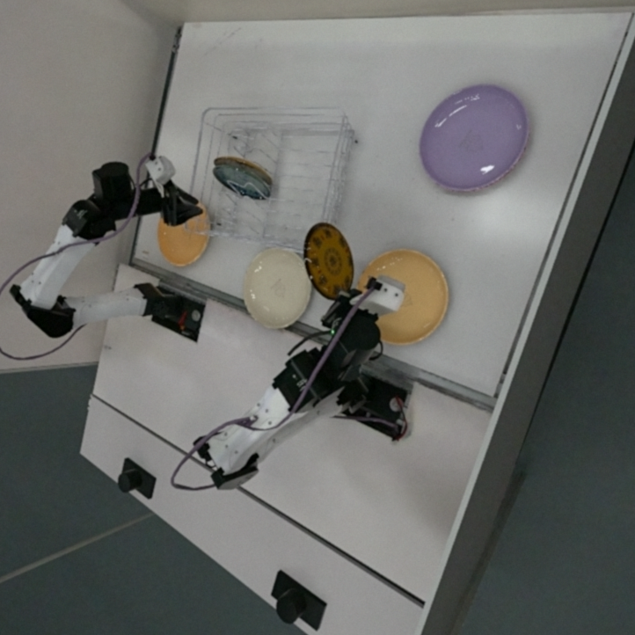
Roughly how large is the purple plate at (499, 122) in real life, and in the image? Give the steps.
Real size ~ 19.4 cm
Edges: (439, 103), (508, 171)
Size in the image = sqrt((508 - 439)**2 + (171 - 103)**2) = 97 px
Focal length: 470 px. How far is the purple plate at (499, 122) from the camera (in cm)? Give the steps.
Depth = focal length * real size / size in the image = 470 * 19.4 / 97 = 94.0 cm
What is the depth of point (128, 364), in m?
1.492
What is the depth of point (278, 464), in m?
1.179
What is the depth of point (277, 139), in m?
1.181
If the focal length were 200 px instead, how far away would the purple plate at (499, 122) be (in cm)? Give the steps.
Depth = focal length * real size / size in the image = 200 * 19.4 / 97 = 40.0 cm
